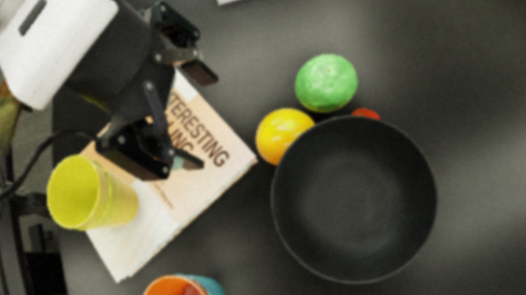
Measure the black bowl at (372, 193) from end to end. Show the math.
True span ≈ 17.3 cm
Edge pixels: (354, 115), (354, 283)
Apparent span = 283 − 115 = 168 px
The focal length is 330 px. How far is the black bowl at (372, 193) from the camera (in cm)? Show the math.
Depth = focal length × true span ÷ apparent span = 330 × 17.3 ÷ 168 = 34.0 cm
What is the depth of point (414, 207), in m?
0.343
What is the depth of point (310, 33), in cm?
47.5
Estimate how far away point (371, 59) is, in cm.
45.4
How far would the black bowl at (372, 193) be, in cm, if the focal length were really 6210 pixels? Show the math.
Depth = focal length × true span ÷ apparent span = 6210 × 17.3 ÷ 168 = 639.5 cm
